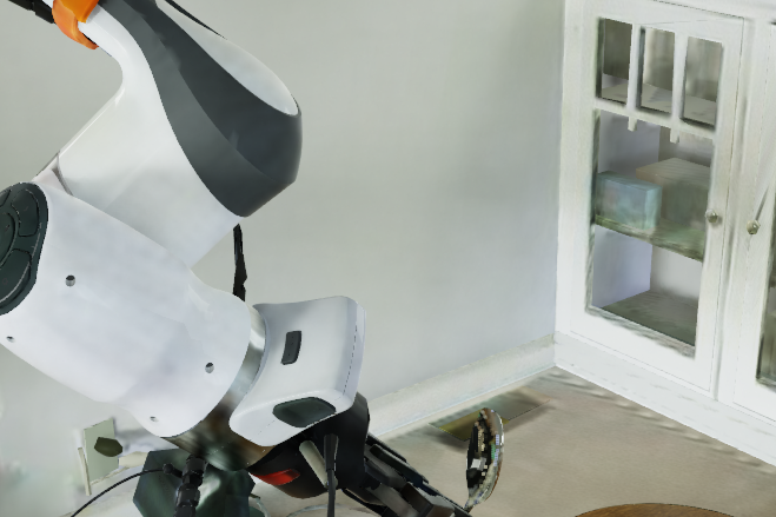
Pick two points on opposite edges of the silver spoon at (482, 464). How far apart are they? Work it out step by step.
Physical span: about 6.4 cm
Endpoints: (478, 503), (490, 408)
Span in the image = sqrt((490 - 478)^2 + (503 - 408)^2) = 96 px
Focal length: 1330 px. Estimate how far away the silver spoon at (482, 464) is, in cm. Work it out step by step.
Depth = focal length * physical span / span in the image = 1330 * 6.4 / 96 = 88.7 cm
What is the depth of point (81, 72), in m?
2.370
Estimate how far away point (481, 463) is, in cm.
88.0
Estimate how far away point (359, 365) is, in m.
0.706
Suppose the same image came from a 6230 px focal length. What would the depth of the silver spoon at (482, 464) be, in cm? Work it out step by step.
Depth = focal length * physical span / span in the image = 6230 * 6.4 / 96 = 415.3 cm
